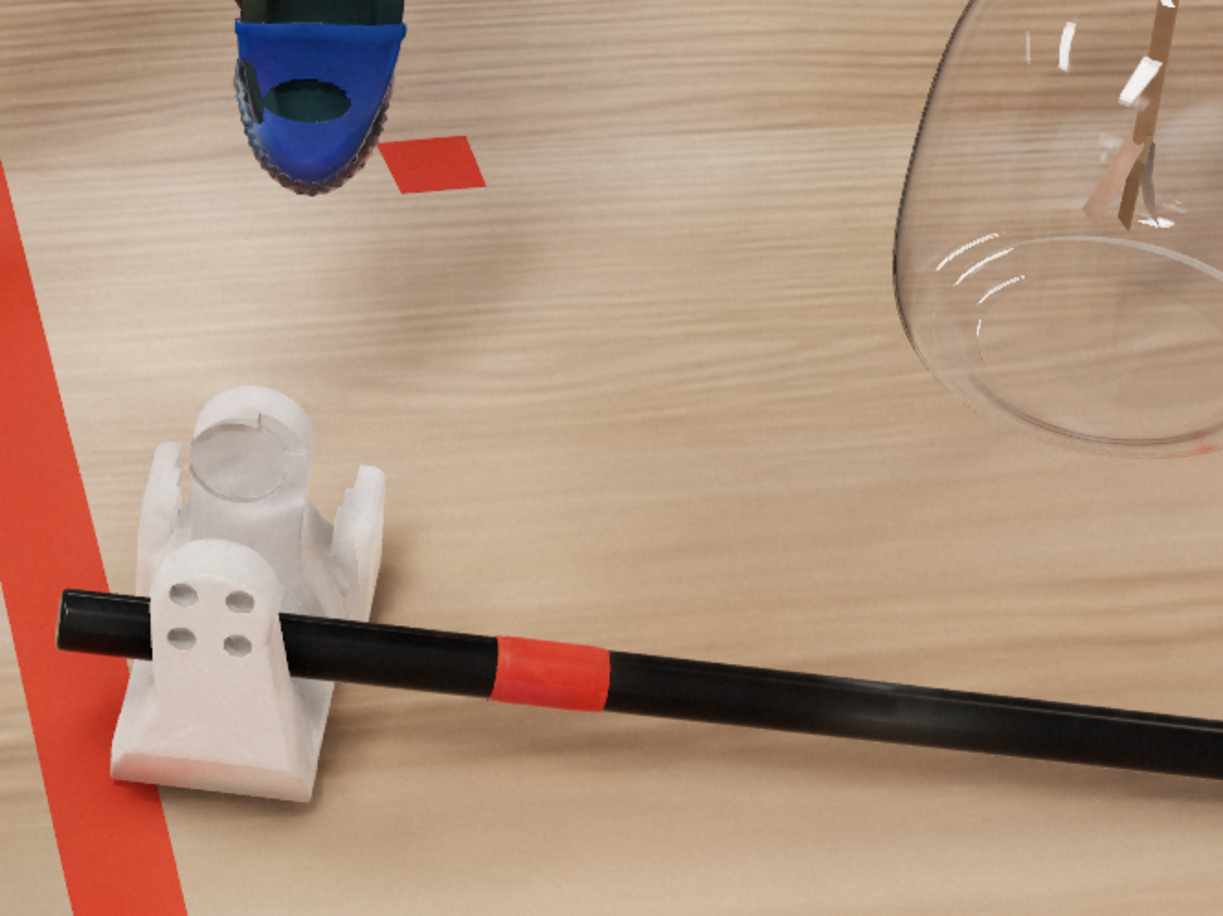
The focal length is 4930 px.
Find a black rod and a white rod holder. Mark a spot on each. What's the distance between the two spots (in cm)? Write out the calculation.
Black rod: at (562, 680), depth ≈ 89.1 cm
White rod holder: at (256, 441), depth ≈ 89.4 cm
Gap across the image ≈ 7.1 cm
Depth gap = 89.4 - 89.1 = 0.3 cm
Total distance = sqrt(gap across the image^2 + depth gap^2) = sqrt(7.1^2 + 0.3^2) = 7.1 cm
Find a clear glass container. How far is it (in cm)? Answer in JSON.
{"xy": [1148, 221], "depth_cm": 95.6}
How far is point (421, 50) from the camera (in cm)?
109.7
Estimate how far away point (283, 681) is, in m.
0.875
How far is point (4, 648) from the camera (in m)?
0.927
